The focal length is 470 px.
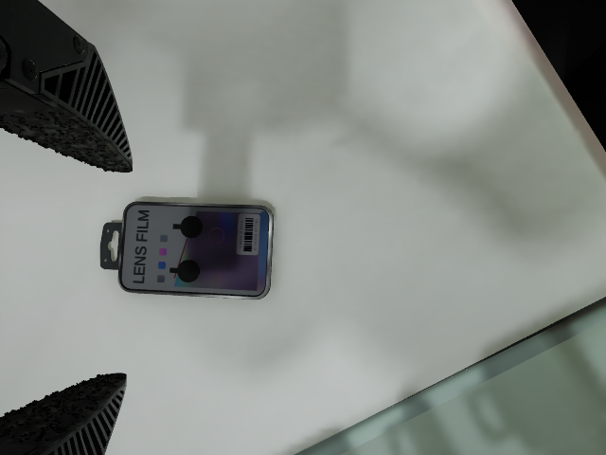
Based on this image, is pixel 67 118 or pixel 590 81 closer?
pixel 67 118

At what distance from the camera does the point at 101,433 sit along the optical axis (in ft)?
0.496

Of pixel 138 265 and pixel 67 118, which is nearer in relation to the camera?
pixel 67 118

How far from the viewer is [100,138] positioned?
0.153 meters

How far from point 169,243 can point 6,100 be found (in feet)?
0.538

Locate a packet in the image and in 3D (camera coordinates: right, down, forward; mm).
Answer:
[216, 234], at (-51, 4, 278)

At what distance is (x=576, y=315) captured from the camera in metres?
0.258

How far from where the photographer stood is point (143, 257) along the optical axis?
28.2cm

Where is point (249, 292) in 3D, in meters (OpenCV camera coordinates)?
(-0.031, 0.038, 0.272)

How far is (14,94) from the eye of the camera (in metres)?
0.118

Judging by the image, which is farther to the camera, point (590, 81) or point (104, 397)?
point (590, 81)

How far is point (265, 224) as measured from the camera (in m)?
0.275

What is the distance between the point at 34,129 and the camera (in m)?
0.145

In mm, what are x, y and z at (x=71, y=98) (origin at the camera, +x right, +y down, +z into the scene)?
(-65, -37, 133)

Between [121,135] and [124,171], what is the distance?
1.6cm

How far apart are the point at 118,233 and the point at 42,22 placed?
183 mm

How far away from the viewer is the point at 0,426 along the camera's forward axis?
0.135m

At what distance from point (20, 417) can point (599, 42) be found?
848 millimetres
